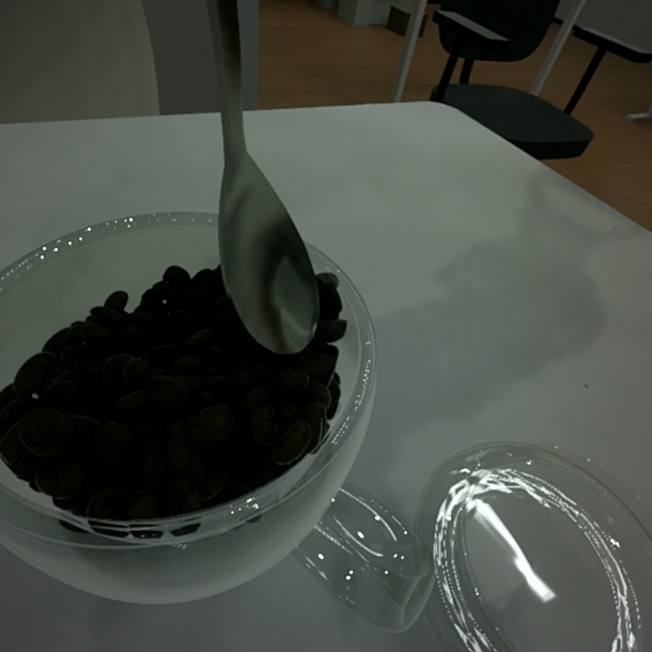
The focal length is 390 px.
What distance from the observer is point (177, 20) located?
104.7 cm

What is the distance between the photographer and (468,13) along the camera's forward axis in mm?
1249

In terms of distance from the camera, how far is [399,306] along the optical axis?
0.716 ft

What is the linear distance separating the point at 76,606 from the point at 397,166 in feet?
1.100

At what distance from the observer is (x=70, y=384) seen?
7.7 cm

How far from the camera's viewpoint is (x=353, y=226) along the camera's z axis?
0.263 metres

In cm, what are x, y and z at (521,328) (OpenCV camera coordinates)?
(11.1, 0.1, 22.1)

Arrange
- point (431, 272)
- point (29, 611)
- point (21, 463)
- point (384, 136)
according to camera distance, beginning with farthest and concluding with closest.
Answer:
point (384, 136) > point (431, 272) > point (29, 611) > point (21, 463)

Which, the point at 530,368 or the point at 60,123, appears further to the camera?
the point at 60,123

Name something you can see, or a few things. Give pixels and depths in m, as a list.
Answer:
- spoon (269, 251): 0.077 m

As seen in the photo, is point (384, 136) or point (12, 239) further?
point (384, 136)

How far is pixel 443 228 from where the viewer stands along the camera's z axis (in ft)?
0.912

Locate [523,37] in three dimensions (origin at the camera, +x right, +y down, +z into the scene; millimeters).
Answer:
(687, -1004, 1369)

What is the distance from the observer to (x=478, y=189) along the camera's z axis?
0.325 m

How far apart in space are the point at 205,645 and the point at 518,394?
161 mm

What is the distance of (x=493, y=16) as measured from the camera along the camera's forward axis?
1.284 metres

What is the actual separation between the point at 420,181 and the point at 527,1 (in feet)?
4.869

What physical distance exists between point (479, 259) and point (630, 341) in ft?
0.321
